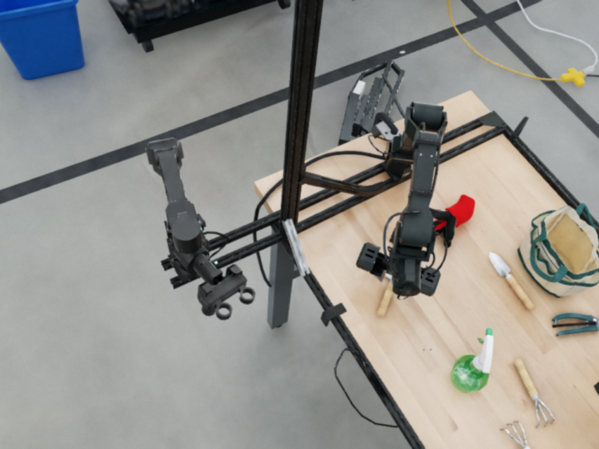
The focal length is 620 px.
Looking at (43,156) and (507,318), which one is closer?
(507,318)

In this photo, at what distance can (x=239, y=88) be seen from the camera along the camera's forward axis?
3.017m

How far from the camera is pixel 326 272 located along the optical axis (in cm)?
152.1

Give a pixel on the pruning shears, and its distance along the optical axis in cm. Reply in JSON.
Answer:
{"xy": [591, 325], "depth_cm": 147.2}

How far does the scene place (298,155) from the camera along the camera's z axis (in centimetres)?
127.9

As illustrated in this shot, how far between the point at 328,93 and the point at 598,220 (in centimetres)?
137.9

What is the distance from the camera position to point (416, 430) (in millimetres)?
1334

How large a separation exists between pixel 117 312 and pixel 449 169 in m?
1.379

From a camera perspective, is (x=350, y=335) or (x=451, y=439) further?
(x=350, y=335)

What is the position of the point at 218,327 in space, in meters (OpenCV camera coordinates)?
(-0.307, 0.394, 2.370)

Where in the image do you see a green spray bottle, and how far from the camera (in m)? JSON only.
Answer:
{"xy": [463, 373], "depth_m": 1.341}

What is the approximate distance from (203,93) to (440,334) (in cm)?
193.9

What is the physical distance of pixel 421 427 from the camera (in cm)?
133.8

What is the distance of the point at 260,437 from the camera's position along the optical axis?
7.116ft

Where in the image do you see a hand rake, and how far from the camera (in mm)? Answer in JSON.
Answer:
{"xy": [521, 372], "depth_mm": 1401}

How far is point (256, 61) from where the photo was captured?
312.2cm

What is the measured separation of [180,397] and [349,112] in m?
1.481

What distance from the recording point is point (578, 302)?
1.522 metres

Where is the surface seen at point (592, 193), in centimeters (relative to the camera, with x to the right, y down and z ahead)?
(134.8, -14.4, 282.4)

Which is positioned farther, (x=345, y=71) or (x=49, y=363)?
(x=345, y=71)
